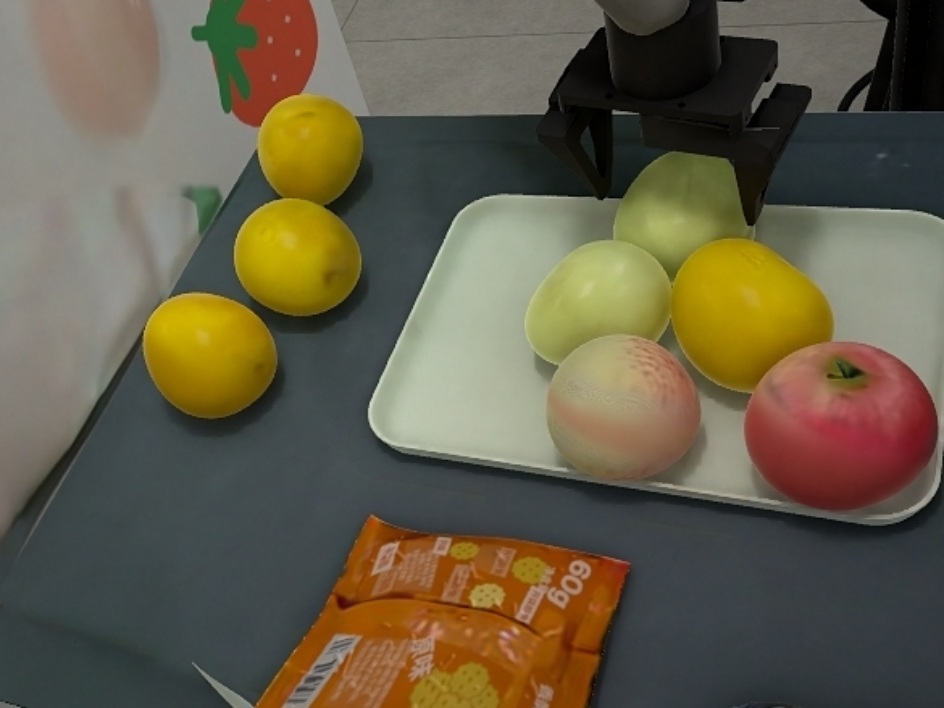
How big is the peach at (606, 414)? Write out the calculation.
Real span ≈ 7.9 cm
Edges: (553, 441), (688, 374)
Span in pixels = √((688 − 553)² + (441 − 374)²) = 151 px
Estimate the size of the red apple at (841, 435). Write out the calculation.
Real span ≈ 8.3 cm
Edges: (841, 341), (841, 511)
Span in pixels = 511 − 341 = 170 px
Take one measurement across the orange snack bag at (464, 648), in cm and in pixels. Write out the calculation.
Real span ≈ 14.6 cm
Edges: (323, 609), (595, 685)
Span in pixels = √((595 − 323)² + (685 − 609)²) = 282 px
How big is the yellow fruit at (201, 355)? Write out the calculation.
Real span ≈ 8.5 cm
Edges: (143, 355), (277, 355)
Span in pixels = 277 − 143 = 134 px
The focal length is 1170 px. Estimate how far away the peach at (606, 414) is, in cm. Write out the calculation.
Distance from the camera = focal length × real span / span in pixels = 1170 × 7.9 / 151 = 61.2 cm
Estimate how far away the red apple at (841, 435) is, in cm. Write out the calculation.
Distance from the camera = focal length × real span / span in pixels = 1170 × 8.3 / 170 = 57.1 cm
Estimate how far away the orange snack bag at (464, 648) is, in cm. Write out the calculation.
Distance from the camera = focal length × real span / span in pixels = 1170 × 14.6 / 282 = 60.6 cm
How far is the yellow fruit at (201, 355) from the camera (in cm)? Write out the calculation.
Distance from the camera = focal length × real span / span in pixels = 1170 × 8.5 / 134 = 74.2 cm
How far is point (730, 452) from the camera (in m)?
0.634
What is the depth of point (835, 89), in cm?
187.3
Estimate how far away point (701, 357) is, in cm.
63.6
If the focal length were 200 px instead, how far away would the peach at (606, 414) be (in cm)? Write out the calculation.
Distance from the camera = focal length × real span / span in pixels = 200 × 7.9 / 151 = 10.5 cm
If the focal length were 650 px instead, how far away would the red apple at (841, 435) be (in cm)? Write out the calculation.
Distance from the camera = focal length × real span / span in pixels = 650 × 8.3 / 170 = 31.7 cm
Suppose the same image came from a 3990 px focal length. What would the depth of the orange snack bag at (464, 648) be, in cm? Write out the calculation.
Distance from the camera = focal length × real span / span in pixels = 3990 × 14.6 / 282 = 206.6 cm
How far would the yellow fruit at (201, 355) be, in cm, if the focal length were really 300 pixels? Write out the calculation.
Distance from the camera = focal length × real span / span in pixels = 300 × 8.5 / 134 = 19.0 cm
